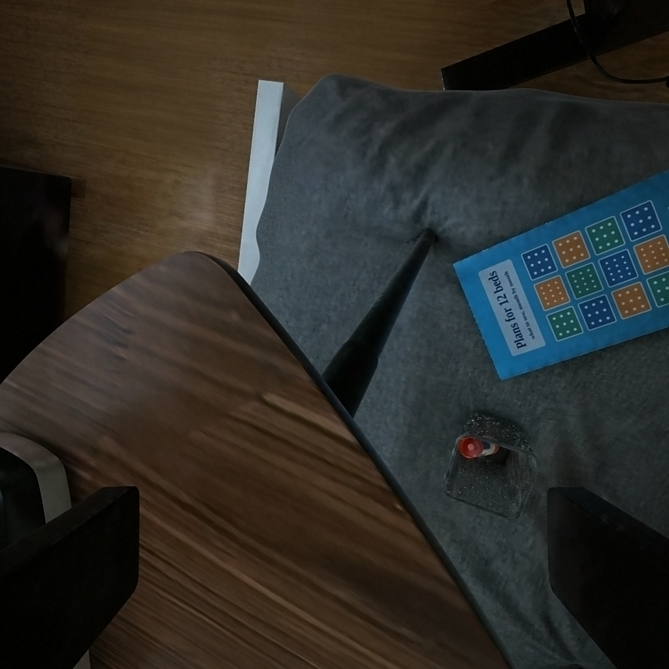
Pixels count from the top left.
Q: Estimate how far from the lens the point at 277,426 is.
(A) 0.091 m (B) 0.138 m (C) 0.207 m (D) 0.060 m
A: B
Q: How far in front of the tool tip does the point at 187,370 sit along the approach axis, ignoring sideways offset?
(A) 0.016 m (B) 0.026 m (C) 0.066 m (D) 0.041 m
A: D
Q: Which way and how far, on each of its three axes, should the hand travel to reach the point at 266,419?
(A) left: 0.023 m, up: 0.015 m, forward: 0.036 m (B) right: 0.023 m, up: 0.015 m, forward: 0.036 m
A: A
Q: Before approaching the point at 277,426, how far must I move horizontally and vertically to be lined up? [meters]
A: left: 0.020 m, up: 0.013 m
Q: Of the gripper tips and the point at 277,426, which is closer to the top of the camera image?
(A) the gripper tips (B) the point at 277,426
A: B
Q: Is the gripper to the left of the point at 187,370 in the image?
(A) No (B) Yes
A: A
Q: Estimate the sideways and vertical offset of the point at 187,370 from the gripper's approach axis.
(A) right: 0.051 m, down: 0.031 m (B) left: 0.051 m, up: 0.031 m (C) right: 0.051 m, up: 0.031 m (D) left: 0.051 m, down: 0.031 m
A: B
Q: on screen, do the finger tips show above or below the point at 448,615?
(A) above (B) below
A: A
